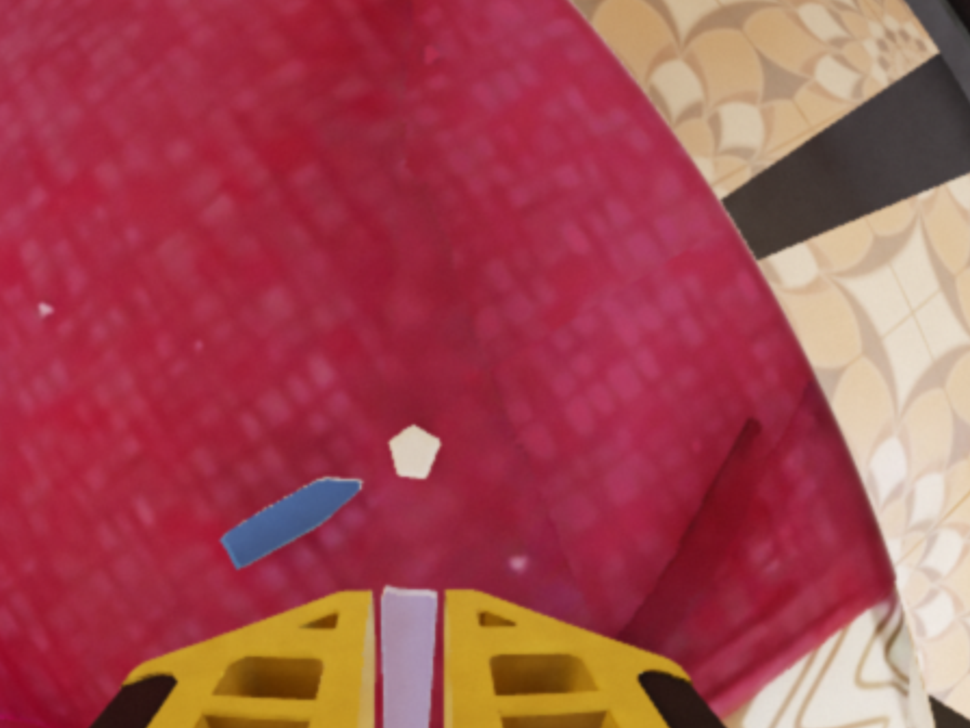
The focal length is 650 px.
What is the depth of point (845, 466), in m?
0.128
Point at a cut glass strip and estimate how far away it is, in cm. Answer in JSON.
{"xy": [412, 622], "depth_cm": 8.9}
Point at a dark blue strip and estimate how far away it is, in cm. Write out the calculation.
Location: (312, 499)
Edge pixels: (227, 553), (357, 480)
Apparent span = √((357 - 227)² + (553 - 480)²) = 149 px
Physical span ≈ 3.1 cm
Depth = focal length · physical span / apparent span = 650 · 3.1 / 149 = 13.5 cm
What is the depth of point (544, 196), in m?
0.125
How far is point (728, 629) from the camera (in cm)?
13.1
